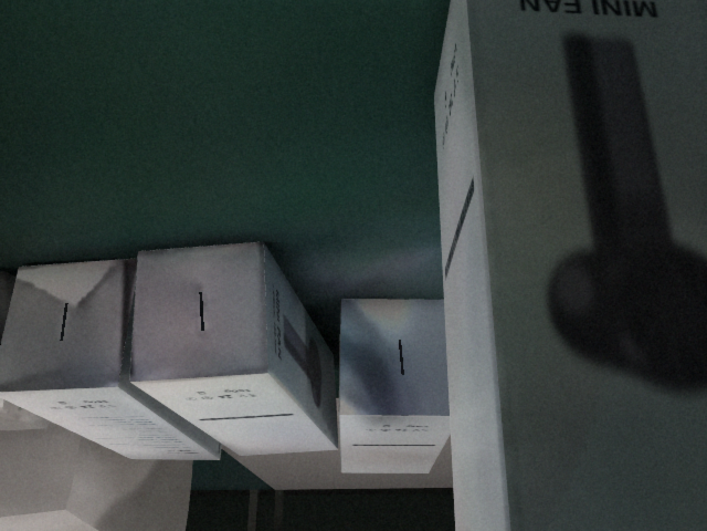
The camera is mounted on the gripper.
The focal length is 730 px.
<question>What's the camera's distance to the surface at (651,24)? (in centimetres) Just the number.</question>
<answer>19.8</answer>
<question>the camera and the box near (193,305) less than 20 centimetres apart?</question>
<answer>No.</answer>
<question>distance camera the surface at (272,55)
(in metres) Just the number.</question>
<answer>0.251</answer>
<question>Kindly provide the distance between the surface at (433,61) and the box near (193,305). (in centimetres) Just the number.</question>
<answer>17.9</answer>
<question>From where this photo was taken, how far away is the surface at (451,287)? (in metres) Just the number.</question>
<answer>0.216</answer>
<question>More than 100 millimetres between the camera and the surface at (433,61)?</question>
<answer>Yes.</answer>
